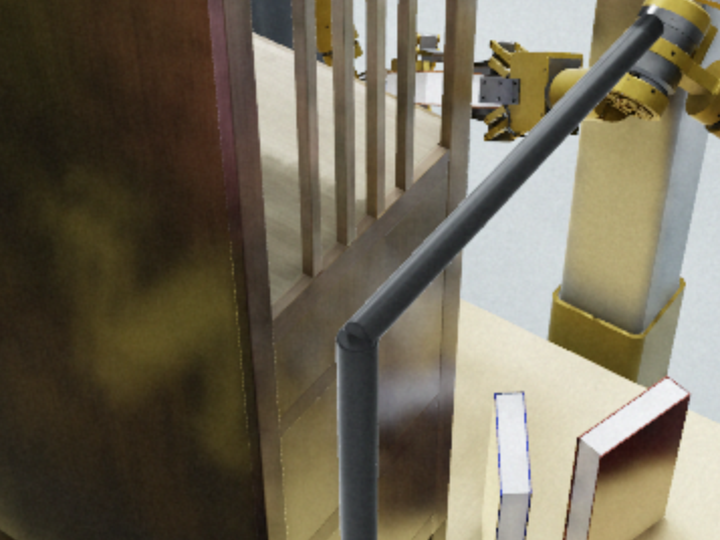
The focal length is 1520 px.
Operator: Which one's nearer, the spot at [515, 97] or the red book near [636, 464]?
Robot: The spot at [515, 97] is closest.
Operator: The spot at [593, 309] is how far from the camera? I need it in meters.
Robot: 2.30 m.
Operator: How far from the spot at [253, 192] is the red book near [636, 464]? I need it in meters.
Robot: The distance is about 0.86 m.
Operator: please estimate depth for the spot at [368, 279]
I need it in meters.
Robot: The spot at [368, 279] sits about 1.47 m away.
